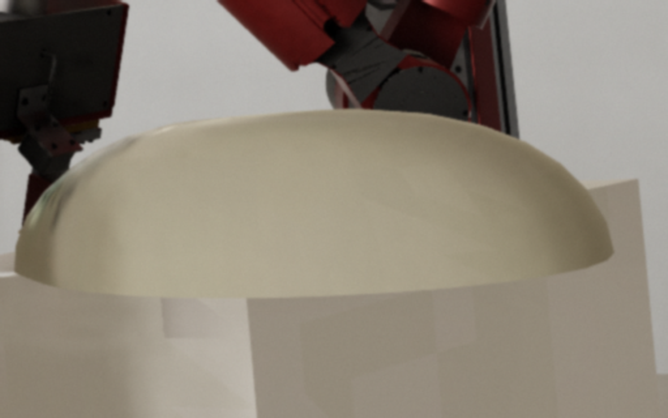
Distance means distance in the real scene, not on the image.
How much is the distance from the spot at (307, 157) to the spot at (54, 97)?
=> about 55.9 cm
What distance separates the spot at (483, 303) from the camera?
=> about 99.4 cm
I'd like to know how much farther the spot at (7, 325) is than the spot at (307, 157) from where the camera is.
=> about 19.3 cm
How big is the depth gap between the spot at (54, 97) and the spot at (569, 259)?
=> about 55.1 cm
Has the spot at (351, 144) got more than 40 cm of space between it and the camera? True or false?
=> true
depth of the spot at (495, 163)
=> about 75.6 cm
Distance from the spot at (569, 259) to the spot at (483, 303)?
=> about 24.8 cm
